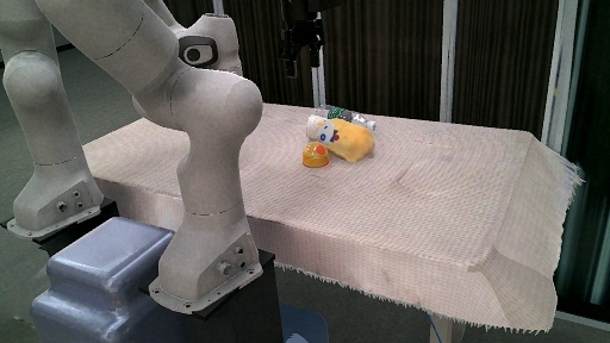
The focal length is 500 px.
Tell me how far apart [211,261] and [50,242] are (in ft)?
1.99

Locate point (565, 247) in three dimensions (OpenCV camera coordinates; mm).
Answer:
(843, 245, 1617)

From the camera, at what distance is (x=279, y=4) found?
1.99 meters

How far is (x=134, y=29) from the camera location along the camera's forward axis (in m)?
0.66

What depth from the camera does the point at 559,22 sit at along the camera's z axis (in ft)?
4.49

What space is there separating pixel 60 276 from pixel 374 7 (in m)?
1.41

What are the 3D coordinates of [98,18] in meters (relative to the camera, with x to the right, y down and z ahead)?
(-0.259, -0.191, 0.625)

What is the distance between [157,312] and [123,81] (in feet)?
1.65

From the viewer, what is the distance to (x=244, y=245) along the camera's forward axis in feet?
3.06

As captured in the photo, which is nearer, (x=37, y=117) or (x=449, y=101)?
(x=37, y=117)

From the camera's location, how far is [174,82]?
31.77 inches

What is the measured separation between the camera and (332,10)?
1.90 m

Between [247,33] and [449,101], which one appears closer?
[449,101]

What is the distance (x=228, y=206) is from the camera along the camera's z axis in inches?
35.14

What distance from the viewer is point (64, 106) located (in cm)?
111.0

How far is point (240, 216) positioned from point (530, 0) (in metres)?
1.11

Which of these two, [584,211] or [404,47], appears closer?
[584,211]
